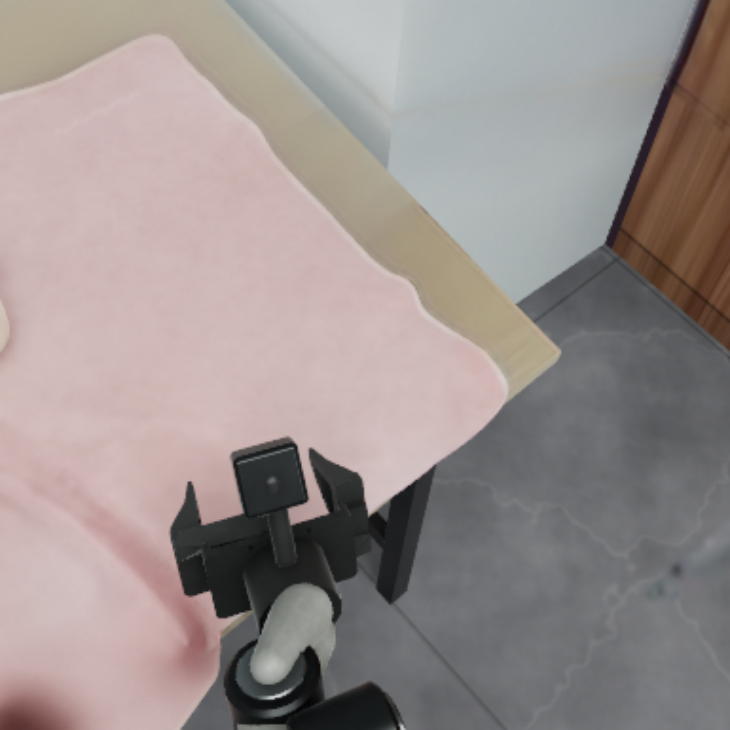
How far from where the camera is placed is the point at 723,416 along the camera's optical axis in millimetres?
1954

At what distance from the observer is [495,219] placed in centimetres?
172.1

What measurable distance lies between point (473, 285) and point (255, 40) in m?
0.440

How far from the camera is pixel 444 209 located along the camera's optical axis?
5.182ft

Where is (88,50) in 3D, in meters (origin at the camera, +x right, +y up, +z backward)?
(-0.328, 0.376, -1.308)

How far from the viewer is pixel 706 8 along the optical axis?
1610mm

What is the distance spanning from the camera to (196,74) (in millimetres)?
1286

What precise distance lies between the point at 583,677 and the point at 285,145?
0.971 meters

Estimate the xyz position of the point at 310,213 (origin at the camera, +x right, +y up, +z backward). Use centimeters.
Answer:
(-5.8, 16.6, -118.1)

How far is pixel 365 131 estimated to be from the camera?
1.384 m

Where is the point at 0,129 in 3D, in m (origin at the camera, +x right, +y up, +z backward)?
(-0.403, 0.264, -1.240)

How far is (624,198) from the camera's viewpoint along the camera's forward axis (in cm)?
202.2

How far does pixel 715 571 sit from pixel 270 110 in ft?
3.575

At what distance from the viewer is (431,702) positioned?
167.4 cm

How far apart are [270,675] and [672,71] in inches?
54.73

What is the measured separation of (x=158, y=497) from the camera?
102.0 cm
